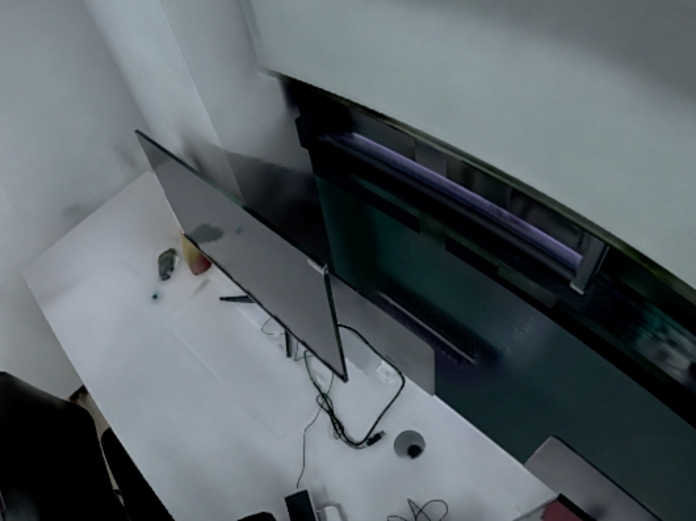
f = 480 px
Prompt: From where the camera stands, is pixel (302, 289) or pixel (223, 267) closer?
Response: That would be pixel (302, 289).

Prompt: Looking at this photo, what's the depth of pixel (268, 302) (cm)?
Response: It's 102.9 cm away.

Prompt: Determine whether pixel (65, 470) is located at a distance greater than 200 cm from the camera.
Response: No.

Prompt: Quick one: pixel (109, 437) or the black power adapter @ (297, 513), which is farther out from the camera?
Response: Farther: pixel (109, 437)

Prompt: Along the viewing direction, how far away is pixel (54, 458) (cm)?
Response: Depth: 96.0 cm.

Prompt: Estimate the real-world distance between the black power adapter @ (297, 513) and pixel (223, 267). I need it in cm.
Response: Best guess: 60.0 cm.

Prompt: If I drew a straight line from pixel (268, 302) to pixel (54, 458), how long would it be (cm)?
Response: Approximately 67.5 cm.

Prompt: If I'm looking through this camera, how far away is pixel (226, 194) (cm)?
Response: The depth is 80.7 cm.

